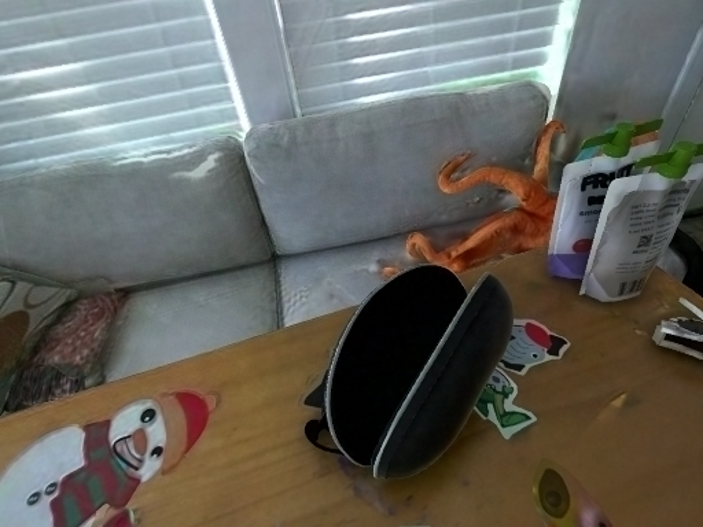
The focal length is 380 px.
Camera-to-red scarf located at (69, 334) range?
Options: 636 mm | 398 mm | 1017 mm
Answer: 1017 mm
How far does the white sunglasses located at (681, 323) lie from the point of view of this shot?
Options: 184 mm | 283 mm
Answer: 283 mm
Between the surface at (315, 372) and the surface at (438, 524), which is at greater depth?
Options: the surface at (438, 524) | the surface at (315, 372)
Answer: the surface at (315, 372)
Say which is nearer to the lens: the surface at (554, 302) or the surface at (548, 375).
Options: the surface at (548, 375) | the surface at (554, 302)
Answer: the surface at (548, 375)
How far away does the black glasses case located at (376, 382) sit from the point where this was shot?
Options: 555 mm | 281 mm
Answer: 281 mm
How much distance lies between the red scarf located at (69, 334) and the surface at (591, 464), point to point?
Options: 2079 mm | 3615 mm | 1196 mm | 688 mm
Answer: 1196 mm
